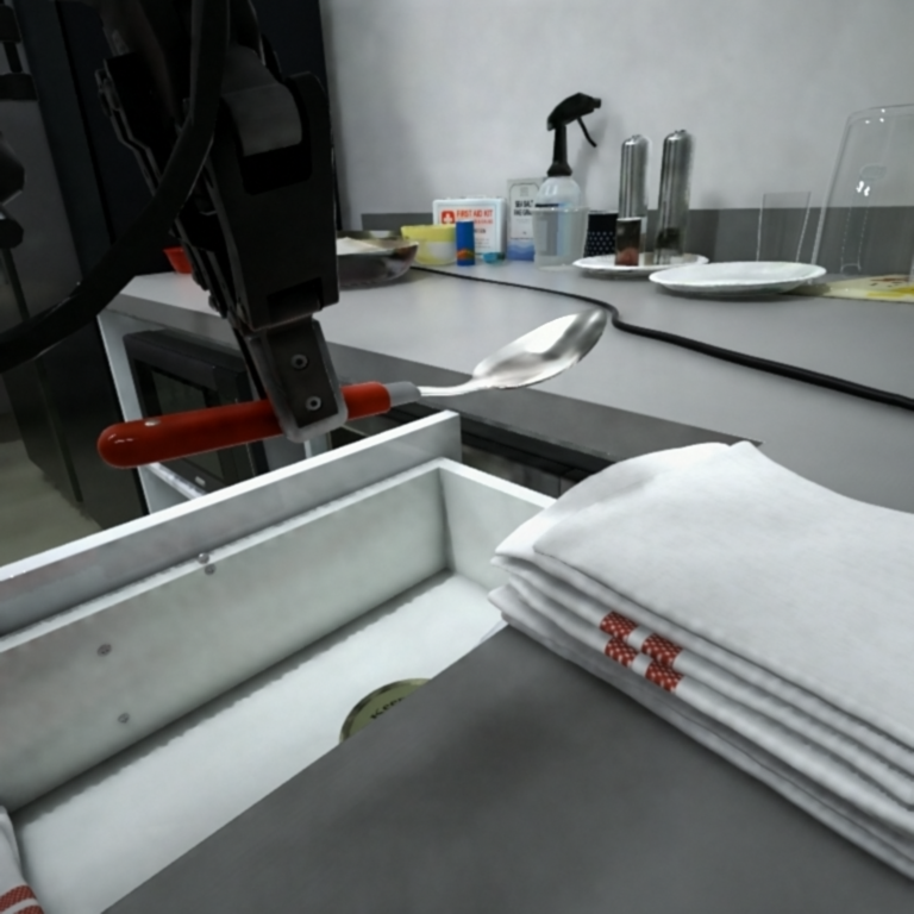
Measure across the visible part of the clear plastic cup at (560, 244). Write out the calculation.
True size ≈ 11.4 cm
Edges: (560, 206), (560, 271)
Size in pixels = 271 - 206 = 65 px
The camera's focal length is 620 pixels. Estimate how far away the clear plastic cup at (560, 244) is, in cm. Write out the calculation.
Depth = focal length · true size / size in pixels = 620 · 11.4 / 65 = 108.7 cm
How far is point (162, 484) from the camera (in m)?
1.613
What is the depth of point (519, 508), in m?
0.501
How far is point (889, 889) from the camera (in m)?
0.143
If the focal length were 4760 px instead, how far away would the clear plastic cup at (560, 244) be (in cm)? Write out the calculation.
Depth = focal length · true size / size in pixels = 4760 · 11.4 / 65 = 834.8 cm
